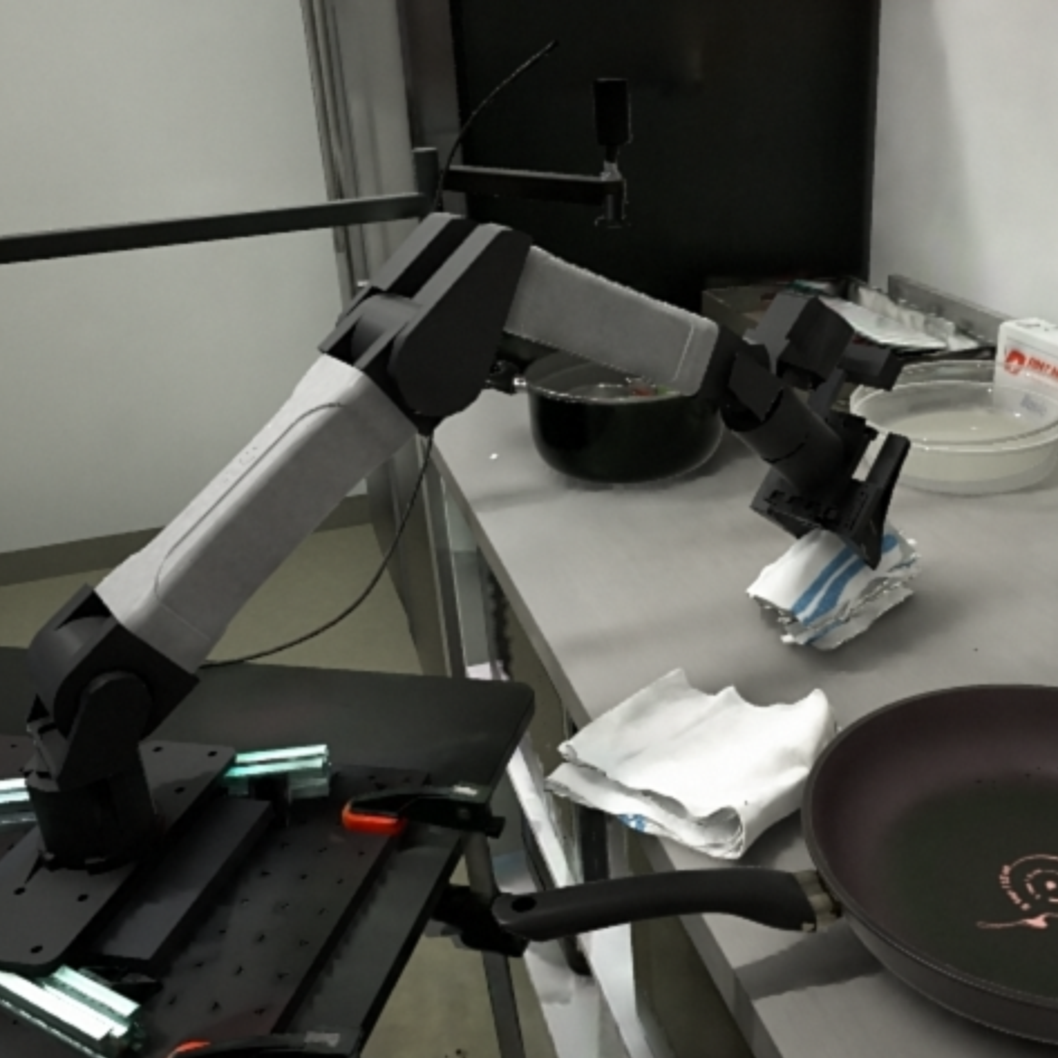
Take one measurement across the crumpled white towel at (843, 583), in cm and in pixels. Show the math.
Real size ≈ 10.4 cm
Edge pixels: (806, 534), (872, 621)
Size in the image = √((872 - 806)² + (621 - 534)²) = 109 px
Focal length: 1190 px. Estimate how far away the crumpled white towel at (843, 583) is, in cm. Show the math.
Distance from the camera = focal length · real size / size in the image = 1190 · 10.4 / 109 = 113.5 cm
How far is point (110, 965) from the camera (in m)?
0.657
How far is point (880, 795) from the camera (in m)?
0.838
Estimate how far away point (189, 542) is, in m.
0.675
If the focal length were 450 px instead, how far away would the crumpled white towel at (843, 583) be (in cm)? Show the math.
Distance from the camera = focal length · real size / size in the image = 450 · 10.4 / 109 = 42.9 cm
